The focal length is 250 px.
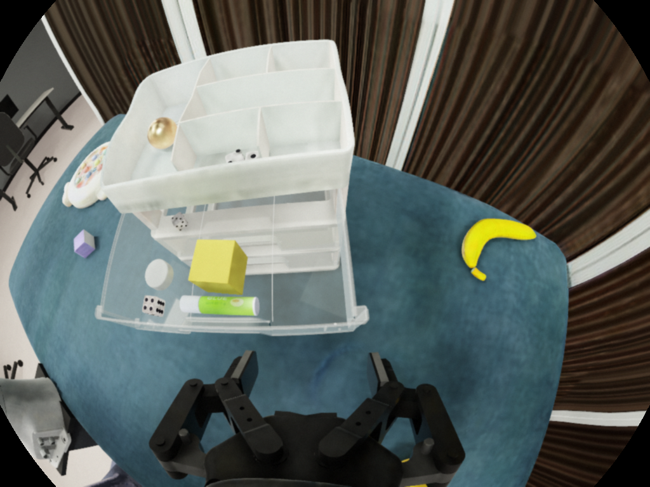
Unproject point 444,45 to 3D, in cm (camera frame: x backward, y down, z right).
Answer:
(-33.6, -38.2, 22.9)

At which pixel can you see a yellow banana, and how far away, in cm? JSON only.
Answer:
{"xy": [501, 227], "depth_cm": 34.1}

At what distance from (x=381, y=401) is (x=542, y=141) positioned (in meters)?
0.48

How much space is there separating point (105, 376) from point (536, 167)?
0.86 meters

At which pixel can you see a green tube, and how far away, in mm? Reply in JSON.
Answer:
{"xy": [226, 302], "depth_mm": 180}

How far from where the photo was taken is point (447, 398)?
0.27 meters

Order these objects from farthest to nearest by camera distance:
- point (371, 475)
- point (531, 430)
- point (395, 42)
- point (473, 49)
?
point (395, 42), point (473, 49), point (531, 430), point (371, 475)

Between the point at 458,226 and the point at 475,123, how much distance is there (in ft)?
0.75

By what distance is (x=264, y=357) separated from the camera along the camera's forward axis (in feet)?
0.97

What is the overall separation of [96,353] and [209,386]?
38.2 cm

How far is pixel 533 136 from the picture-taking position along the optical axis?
310 mm

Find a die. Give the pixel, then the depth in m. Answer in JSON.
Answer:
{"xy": [153, 309], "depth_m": 0.175}

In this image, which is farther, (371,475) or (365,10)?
(365,10)

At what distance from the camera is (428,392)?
11.2cm

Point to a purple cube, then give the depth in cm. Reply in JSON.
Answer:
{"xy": [83, 238], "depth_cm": 33.5}

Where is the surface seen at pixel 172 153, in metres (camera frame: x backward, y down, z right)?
(-0.151, -0.066, -0.111)

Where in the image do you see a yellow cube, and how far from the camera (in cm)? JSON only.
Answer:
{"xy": [225, 271], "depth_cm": 17.0}

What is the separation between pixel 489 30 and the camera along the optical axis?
242mm

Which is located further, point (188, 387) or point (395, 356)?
point (395, 356)

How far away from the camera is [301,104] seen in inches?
6.24

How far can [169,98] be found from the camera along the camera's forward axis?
0.733 ft

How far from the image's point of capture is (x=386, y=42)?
0.38m
